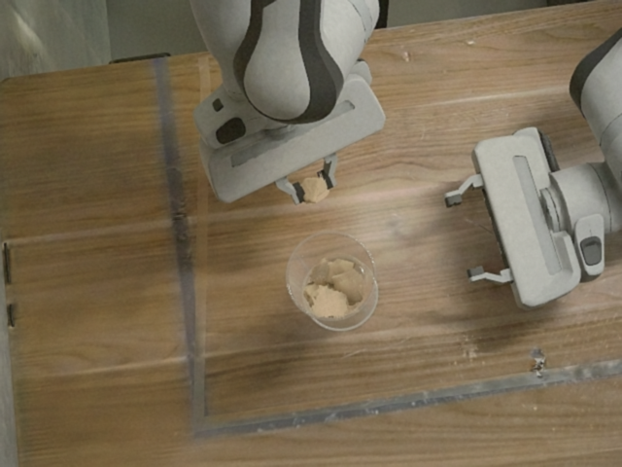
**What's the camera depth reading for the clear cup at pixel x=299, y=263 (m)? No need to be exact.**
It's roughly 1.2 m from the lens.

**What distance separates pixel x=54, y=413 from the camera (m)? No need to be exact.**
Estimated at 1.4 m.

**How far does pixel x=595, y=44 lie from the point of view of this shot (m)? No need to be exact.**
1.5 m or so.

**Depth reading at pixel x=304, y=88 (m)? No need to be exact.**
Roughly 1.0 m from the viewpoint.

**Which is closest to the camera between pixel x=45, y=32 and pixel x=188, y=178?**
Looks like pixel x=188, y=178.

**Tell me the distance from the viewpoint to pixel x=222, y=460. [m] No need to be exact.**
It's roughly 1.4 m from the lens.

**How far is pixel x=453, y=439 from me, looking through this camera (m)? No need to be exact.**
1.4 m.

